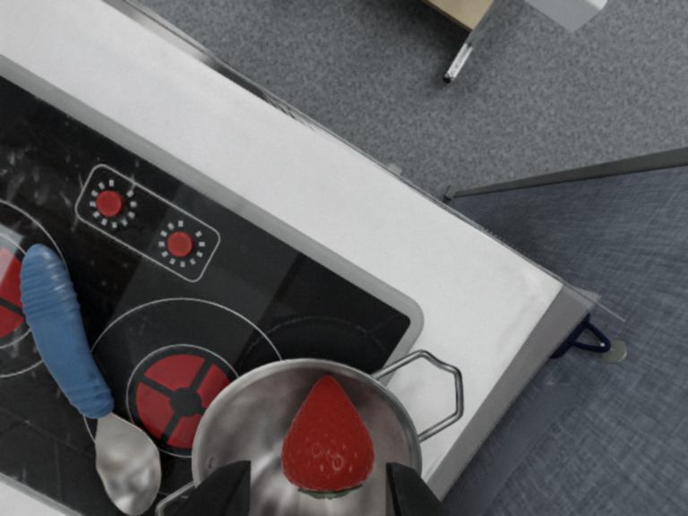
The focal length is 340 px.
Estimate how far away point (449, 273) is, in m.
0.170
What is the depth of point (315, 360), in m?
0.141
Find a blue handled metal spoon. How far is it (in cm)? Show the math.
Location: (66, 345)
Opposite edges: (26, 251), (149, 507)
Apparent size = √((149 − 26)² + (507 − 251)²) = 284 px
Real size ≈ 13.7 cm
Distance = focal length × real size ÷ apparent size = 340 × 13.7 ÷ 284 = 16.4 cm
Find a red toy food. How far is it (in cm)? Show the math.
Location: (320, 464)
Opposite edges: (293, 421), (372, 468)
Apparent size = √((372 − 293)² + (468 − 421)²) = 92 px
Real size ≈ 3.9 cm
Distance = focal length × real size ÷ apparent size = 340 × 3.9 ÷ 92 = 14.4 cm
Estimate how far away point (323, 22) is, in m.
0.748
